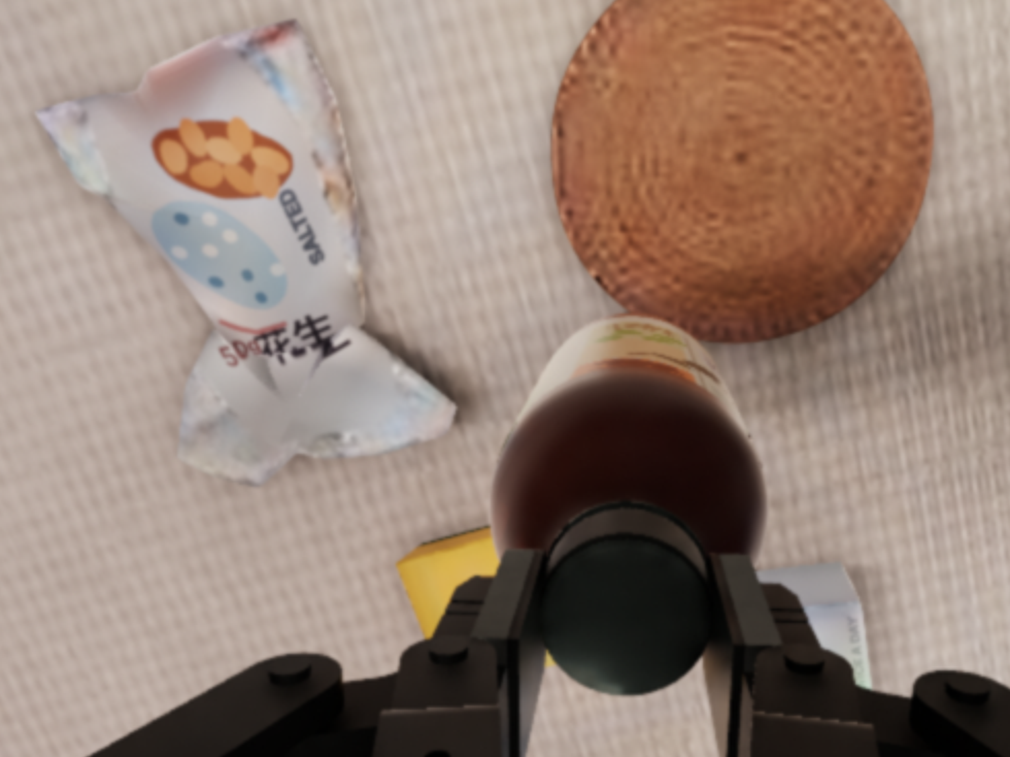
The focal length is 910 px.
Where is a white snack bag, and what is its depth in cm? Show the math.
Location: (254, 102)
Endpoints: (167, 59), (330, 457)
Apparent size = sqrt((330 - 167)**2 + (457 - 59)**2) = 430 px
Physical size ~ 17.0 cm
Distance from the camera = focal length * physical size / apparent size = 910 * 17.0 / 430 = 36.0 cm
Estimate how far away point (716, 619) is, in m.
0.14
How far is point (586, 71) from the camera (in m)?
0.36
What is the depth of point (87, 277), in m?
0.40
